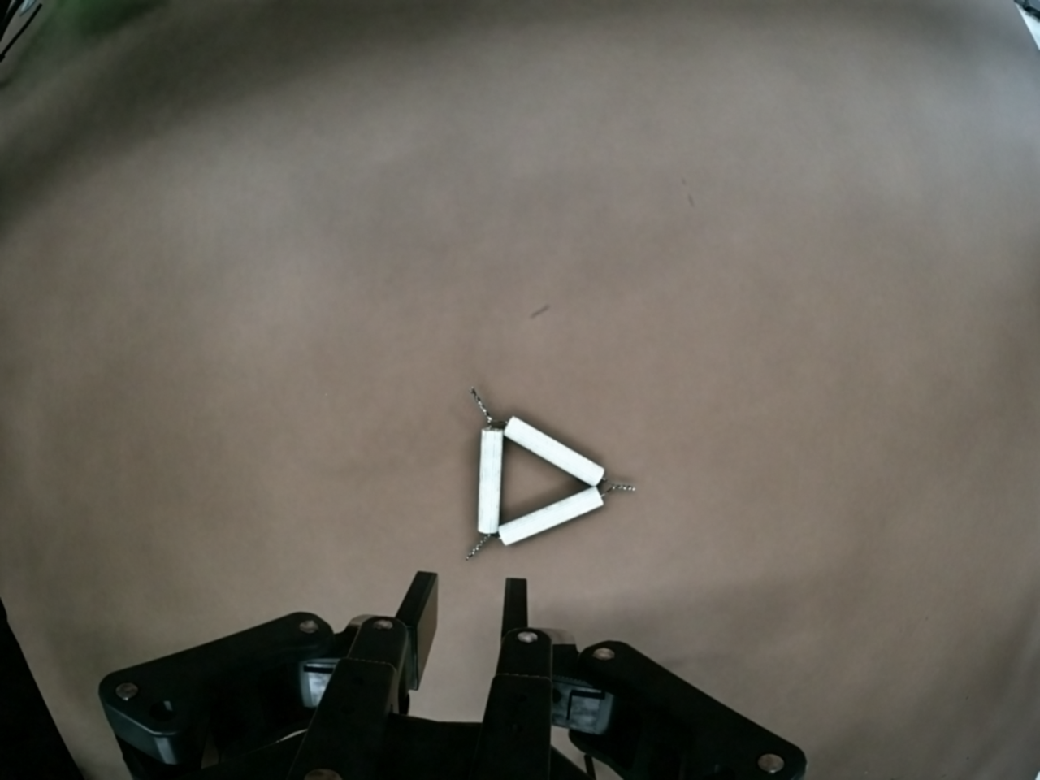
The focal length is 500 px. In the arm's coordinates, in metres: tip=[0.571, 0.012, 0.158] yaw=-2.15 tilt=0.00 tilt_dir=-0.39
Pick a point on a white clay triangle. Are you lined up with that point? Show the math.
White clay triangle: pixel (485, 505)
Where the gripper would land: (488, 521)
Gap right in the picture ≈ -0.002 m
Gap up in the picture ≈ 0.008 m
Picture right, in the arm's axes = (cos(yaw), sin(yaw)) = (cos(-2.15), sin(-2.15)) = (-0.547, -0.837)
Picture up, in the arm's axes = (-sin(yaw), cos(yaw)) = (0.837, -0.547)
Move = gap right × picture right + gap up × picture up = -0.002 × (-0.547, -0.837) + 0.008 × (0.837, -0.547) = (0.008, -0.003) m
Target = tip + move = (0.571, 0.012) + (0.008, -0.003) = (0.579, 0.009) m
Length of the move = √(0.008² + (-0.003)²) = 0.009 m
Lined up (within 0.02 m)? 0.009 < 0.02, so yes
